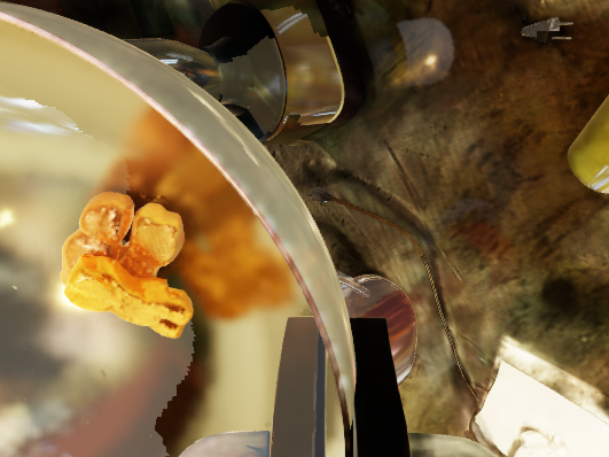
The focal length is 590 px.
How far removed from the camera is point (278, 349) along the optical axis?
0.133 metres

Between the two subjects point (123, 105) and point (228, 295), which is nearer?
point (123, 105)

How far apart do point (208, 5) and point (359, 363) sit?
927mm

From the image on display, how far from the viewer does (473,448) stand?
0.076m

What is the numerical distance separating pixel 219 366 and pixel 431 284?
624 mm

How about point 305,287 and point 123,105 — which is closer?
point 305,287

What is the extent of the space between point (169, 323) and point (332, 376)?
0.150ft

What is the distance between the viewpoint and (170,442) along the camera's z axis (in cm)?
14.5

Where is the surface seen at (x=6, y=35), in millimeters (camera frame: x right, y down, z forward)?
(-50, -33, 100)

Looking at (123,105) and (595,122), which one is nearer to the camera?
(123,105)

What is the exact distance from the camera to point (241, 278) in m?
0.140

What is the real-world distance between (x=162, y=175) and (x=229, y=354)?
0.046m

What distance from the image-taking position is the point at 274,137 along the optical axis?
2.441 ft

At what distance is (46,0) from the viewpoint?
773mm

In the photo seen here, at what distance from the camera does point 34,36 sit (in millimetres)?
100

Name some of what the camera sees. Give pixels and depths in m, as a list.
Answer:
- flat rectangular sheet [502, 408]: 0.715 m
- light orange gummy sweet [151, 227]: 0.134 m
- power cable [545, 32]: 0.541 m
- blender [265, 47]: 0.681 m

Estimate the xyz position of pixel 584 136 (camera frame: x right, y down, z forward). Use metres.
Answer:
(0.241, -0.080, 0.501)

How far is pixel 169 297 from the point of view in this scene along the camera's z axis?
13.6cm
